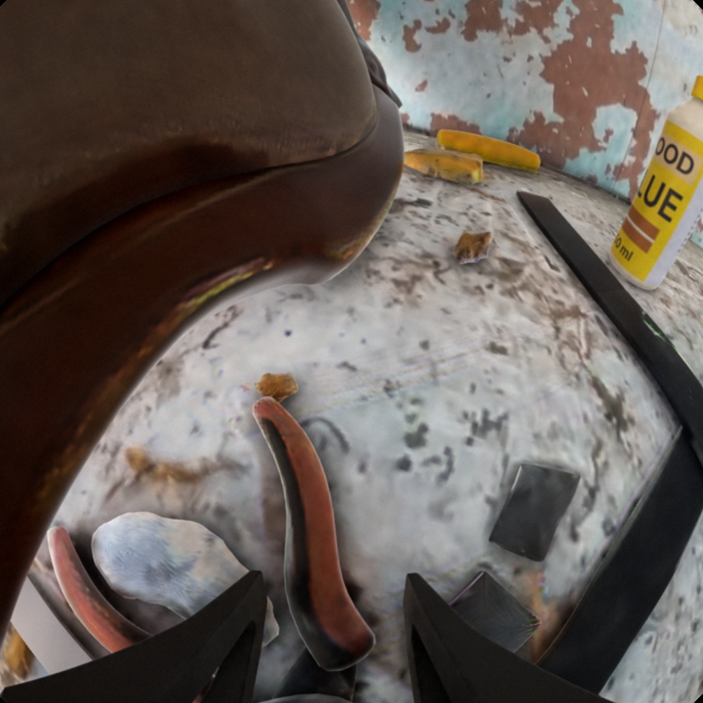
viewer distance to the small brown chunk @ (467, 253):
7.5 inches
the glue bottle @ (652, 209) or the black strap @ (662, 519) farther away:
the glue bottle
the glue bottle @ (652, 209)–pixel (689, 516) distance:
7.7 inches
